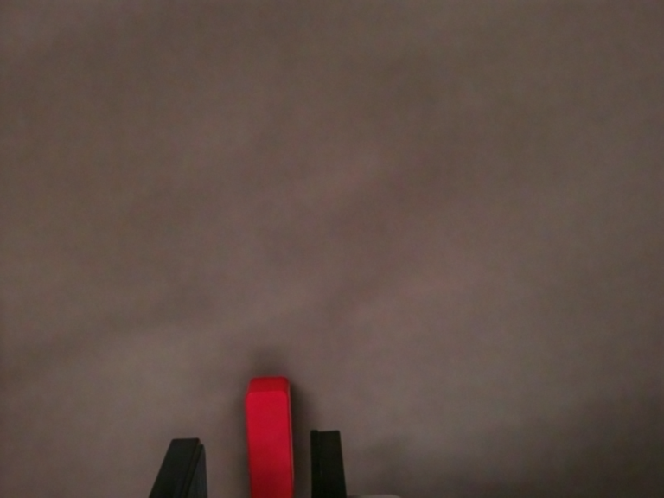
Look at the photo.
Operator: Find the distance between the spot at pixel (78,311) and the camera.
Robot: approx. 18.3 cm
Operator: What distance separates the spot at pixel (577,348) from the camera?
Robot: approx. 19.1 cm
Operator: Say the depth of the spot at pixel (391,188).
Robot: approx. 18.3 cm
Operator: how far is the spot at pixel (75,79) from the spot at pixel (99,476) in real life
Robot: approx. 11.2 cm
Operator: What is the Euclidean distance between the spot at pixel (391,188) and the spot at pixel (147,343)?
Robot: approx. 8.2 cm
